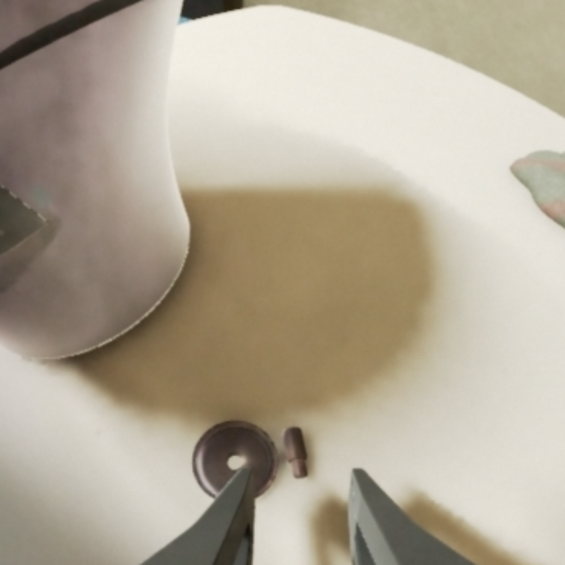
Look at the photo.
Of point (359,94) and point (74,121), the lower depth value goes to point (74,121).
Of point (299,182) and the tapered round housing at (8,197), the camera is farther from point (299,182).
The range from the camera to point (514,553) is 11 centimeters.
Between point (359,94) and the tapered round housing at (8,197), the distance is 30 centimeters.
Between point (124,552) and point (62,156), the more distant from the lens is point (124,552).
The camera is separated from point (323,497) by 13 centimeters.
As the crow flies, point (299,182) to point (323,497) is 17 centimeters.
